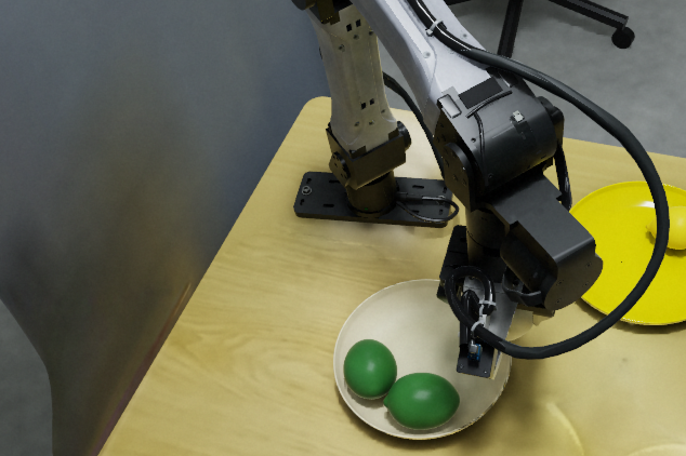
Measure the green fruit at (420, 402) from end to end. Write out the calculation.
Actual size ≈ 6.6 cm
Edge pixels: (399, 424), (445, 378)
Size in pixels = √((445 - 399)² + (424 - 378)²) = 65 px
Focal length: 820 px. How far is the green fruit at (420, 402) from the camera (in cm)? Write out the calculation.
Distance from the camera = focal length × actual size / size in pixels = 820 × 6.6 / 65 = 83.3 cm
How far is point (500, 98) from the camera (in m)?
0.59
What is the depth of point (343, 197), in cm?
104.5
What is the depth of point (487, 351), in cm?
69.2
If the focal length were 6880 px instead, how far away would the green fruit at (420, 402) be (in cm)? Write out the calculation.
Distance from the camera = focal length × actual size / size in pixels = 6880 × 6.6 / 65 = 698.6 cm
